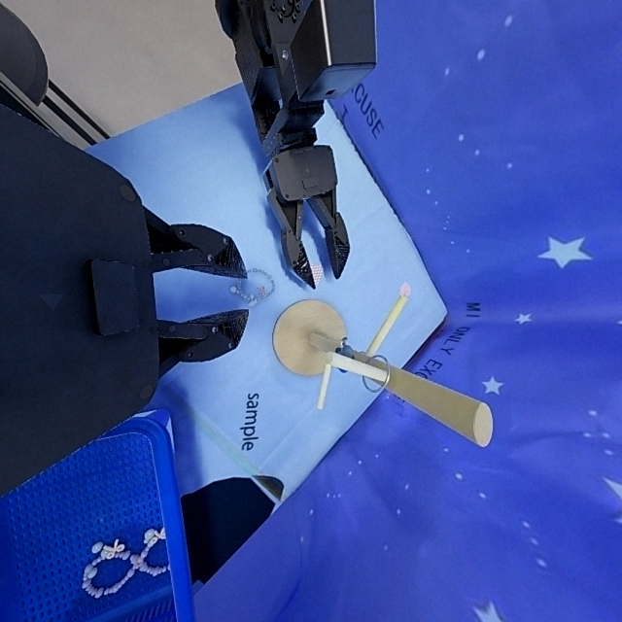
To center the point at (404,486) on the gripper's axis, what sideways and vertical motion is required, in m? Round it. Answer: Right: 0.18 metres, then down: 0.24 metres.
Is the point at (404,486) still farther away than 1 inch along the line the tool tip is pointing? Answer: Yes.
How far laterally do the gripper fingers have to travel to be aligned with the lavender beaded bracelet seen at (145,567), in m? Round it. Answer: Left: 0.17 metres.
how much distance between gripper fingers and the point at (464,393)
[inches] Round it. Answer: 14 inches.
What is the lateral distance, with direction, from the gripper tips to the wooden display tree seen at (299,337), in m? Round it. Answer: Right: 0.03 metres.
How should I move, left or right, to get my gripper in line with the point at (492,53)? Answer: Right.
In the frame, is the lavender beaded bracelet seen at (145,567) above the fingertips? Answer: No.
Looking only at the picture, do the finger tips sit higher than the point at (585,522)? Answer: Yes.
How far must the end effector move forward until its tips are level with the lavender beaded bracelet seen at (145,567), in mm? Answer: 14 millimetres.
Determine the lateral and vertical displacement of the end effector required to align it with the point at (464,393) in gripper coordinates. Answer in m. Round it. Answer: Right: 0.30 metres, then down: 0.16 metres.
